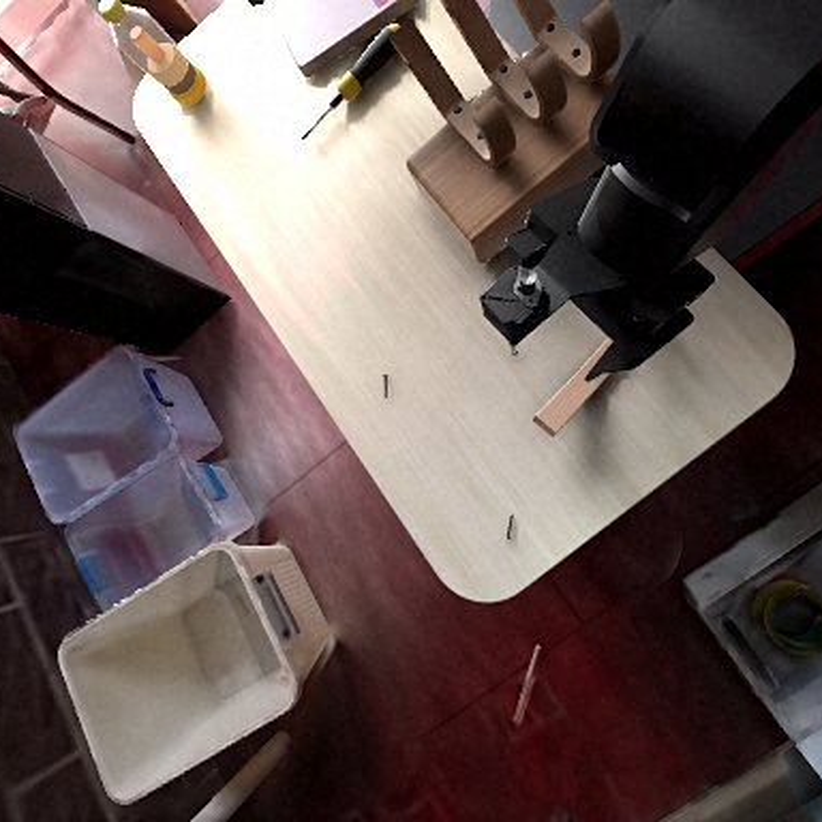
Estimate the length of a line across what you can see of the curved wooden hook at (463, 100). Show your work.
Physical size ≈ 15.3 cm
Edges: (398, 27), (510, 153)
Size in pixels = √((510 - 398)² + (153 - 27)²) = 169 px
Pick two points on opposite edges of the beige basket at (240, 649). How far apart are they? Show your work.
Physical size ≈ 32.2 cm
Edges: (147, 584), (239, 740)
Size in pixels = √((239 - 147)² + (740 - 584)²) = 181 px
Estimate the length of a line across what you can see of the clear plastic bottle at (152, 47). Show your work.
Physical size ≈ 5.0 cm
Edges: (135, 64), (167, 34)
Size in pixels = √((167 - 135)² + (64 - 34)²) = 44 px
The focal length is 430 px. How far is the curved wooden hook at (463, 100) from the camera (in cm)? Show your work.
Depth = focal length · physical size / size in pixels = 430 · 15.3 / 169 = 38.9 cm
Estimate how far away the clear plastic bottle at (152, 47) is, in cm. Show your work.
Depth = focal length · physical size / size in pixels = 430 · 5.0 / 44 = 48.9 cm
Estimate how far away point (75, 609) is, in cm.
94.4
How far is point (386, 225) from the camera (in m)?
0.483
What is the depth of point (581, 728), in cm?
82.6
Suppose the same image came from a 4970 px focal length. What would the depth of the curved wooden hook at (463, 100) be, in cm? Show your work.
Depth = focal length · physical size / size in pixels = 4970 · 15.3 / 169 = 449.9 cm
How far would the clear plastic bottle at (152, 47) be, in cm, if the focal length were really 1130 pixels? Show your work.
Depth = focal length · physical size / size in pixels = 1130 · 5.0 / 44 = 128.4 cm
